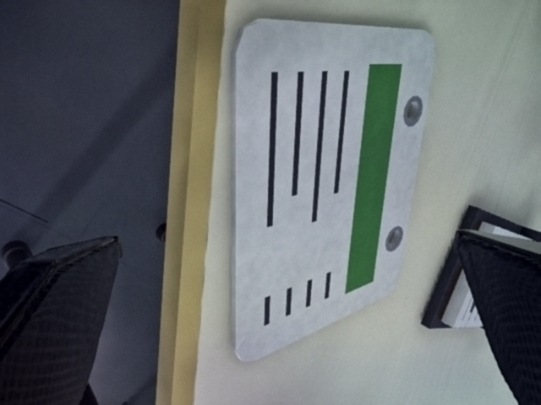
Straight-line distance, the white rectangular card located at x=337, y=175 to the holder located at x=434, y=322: 4.9 inches.
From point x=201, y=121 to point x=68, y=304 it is 2.4 inches.
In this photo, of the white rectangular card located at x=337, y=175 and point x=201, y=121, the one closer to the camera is point x=201, y=121.
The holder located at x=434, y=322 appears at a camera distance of 9.0 inches.
